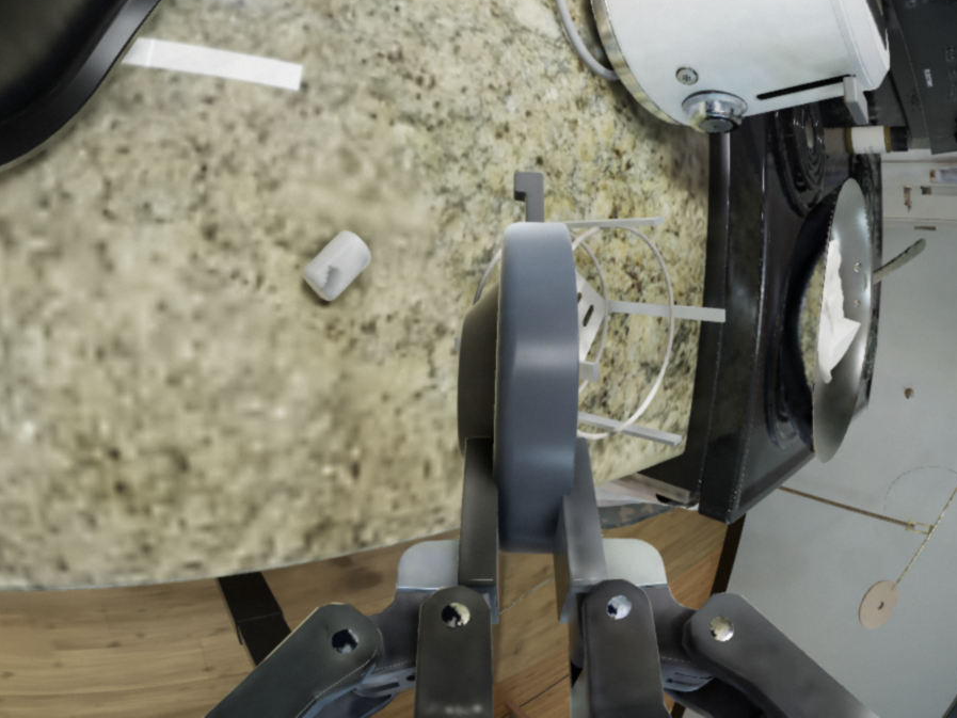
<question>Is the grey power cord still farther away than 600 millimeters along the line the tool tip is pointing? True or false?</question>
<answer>False.</answer>
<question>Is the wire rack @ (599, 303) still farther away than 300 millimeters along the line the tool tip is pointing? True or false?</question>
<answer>False.</answer>
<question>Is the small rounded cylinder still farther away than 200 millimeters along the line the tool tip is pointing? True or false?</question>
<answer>False.</answer>
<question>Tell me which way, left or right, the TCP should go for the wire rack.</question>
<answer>Right.</answer>
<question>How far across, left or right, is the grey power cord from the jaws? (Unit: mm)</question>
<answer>54 millimeters to the right.</answer>
